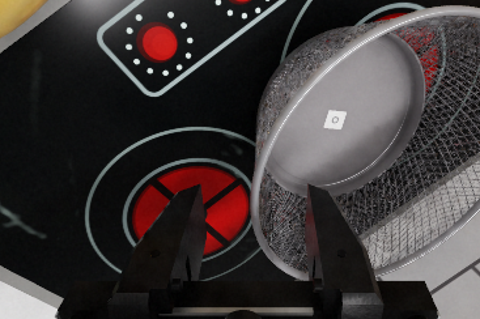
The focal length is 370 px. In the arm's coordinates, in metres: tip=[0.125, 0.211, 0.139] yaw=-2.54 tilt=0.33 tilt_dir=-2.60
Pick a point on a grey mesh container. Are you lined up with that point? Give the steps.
Grey mesh container: pixel (353, 118)
Where the gripper would land: (227, 151)
Error right in the picture ≈ 0.067 m
Error up in the picture ≈ 0.009 m
Picture right, in the arm's axes = (cos(yaw), sin(yaw)) = (cos(-2.54), sin(-2.54)) = (-0.824, -0.566)
Picture up, in the arm's axes = (-sin(yaw), cos(yaw)) = (0.566, -0.824)
Move = error right × picture right + error up × picture up = 0.067 × (-0.824, -0.566) + 0.009 × (0.566, -0.824) = (-0.050, -0.045) m
Goal = tip + move = (0.125, 0.211) + (-0.050, -0.045) = (0.075, 0.166) m
Length of the move = √((-0.050)² + (-0.045)²) = 0.067 m
Lined up (within 0.02 m)? 0.067 ≥ 0.02, so no
